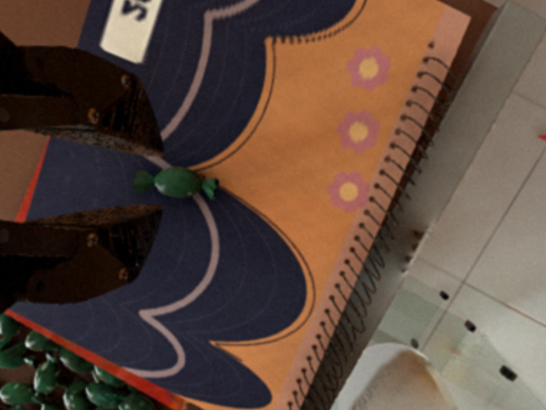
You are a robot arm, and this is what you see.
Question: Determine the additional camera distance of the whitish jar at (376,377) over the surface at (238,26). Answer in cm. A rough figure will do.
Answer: The difference in camera distance, the whitish jar at (376,377) minus the surface at (238,26), is 21cm.

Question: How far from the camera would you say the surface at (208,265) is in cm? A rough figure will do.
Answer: The z-distance from the camera to the surface at (208,265) is 23cm.

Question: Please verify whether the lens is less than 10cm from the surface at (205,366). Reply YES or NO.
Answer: NO

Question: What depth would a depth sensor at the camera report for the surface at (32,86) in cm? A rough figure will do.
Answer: The distance between the lens and the surface at (32,86) is 11cm.

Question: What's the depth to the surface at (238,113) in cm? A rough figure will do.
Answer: Seen from the camera, the surface at (238,113) lies at a depth of 21cm.

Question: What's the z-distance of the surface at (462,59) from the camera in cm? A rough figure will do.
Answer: The surface at (462,59) appears at a camera distance of 23cm.

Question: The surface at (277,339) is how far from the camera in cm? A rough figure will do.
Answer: Along the camera's viewing axis, the surface at (277,339) is 23cm out.

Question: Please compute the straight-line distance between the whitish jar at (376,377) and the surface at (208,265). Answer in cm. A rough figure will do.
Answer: The distance of the whitish jar at (376,377) from the surface at (208,265) is about 30cm.

